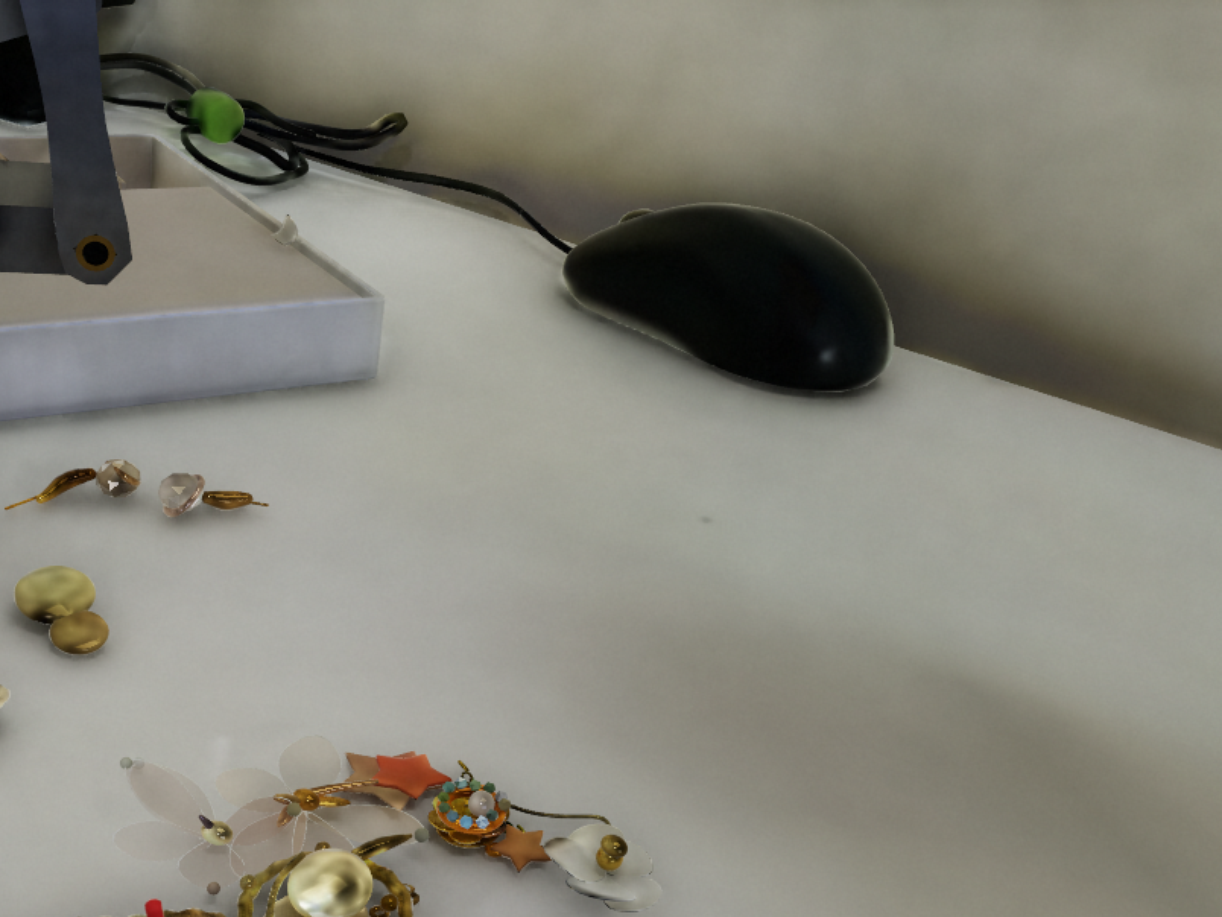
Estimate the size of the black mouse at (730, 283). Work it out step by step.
Actual size: about 10.1 cm
Edges: (589, 237), (893, 338)
Size in pixels = sqrt((893 - 589)^2 + (338 - 237)^2) = 320 px
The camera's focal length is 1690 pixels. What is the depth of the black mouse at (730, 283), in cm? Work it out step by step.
Depth = focal length * actual size / size in pixels = 1690 * 10.1 / 320 = 53.3 cm
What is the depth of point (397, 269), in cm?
54.9
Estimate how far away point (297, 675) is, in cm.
33.0
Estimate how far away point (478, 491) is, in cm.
41.4
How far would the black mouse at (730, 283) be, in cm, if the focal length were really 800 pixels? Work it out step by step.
Depth = focal length * actual size / size in pixels = 800 * 10.1 / 320 = 25.2 cm
